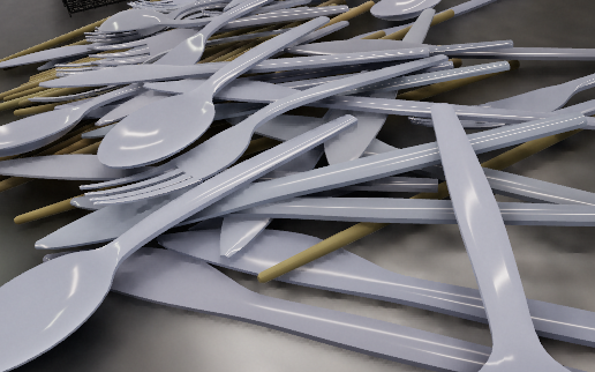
- viewer distance to the spot at (300, 14): 34.5 cm
- range to the spot at (545, 65): 27.7 cm
- lens-to-white plastic spoon at pixel (407, 7) distance: 36.9 cm
- viewer distance to the spot at (501, 310): 13.0 cm
- measured depth of the spot at (247, 371): 14.4 cm
